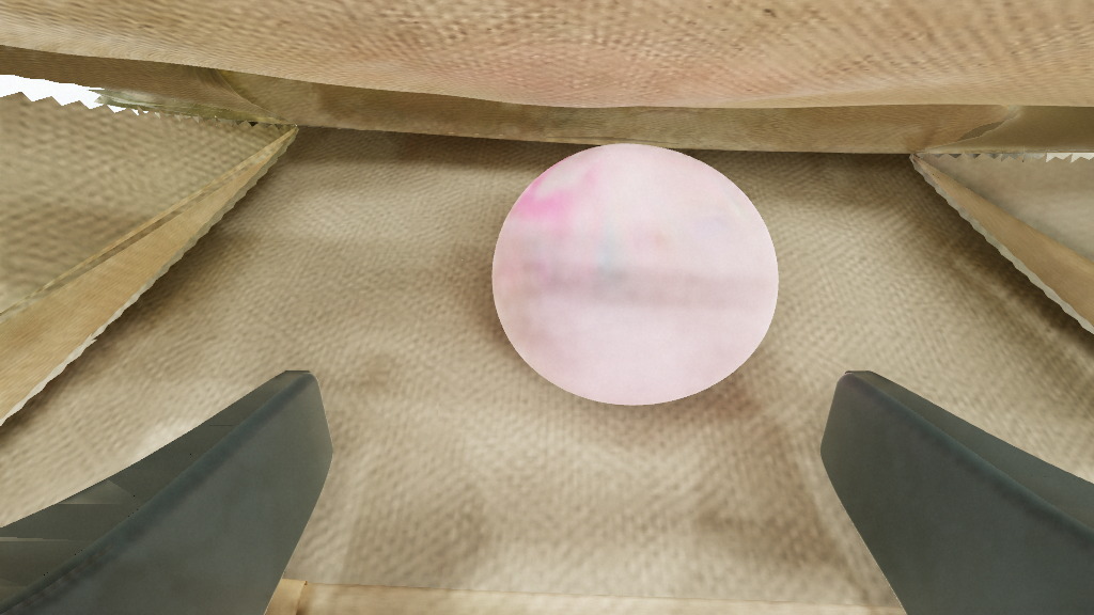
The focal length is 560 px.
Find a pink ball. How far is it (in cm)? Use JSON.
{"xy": [655, 257], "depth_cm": 10.7}
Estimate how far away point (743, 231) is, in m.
0.12
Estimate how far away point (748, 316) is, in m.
0.12
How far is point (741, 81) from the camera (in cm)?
12.2
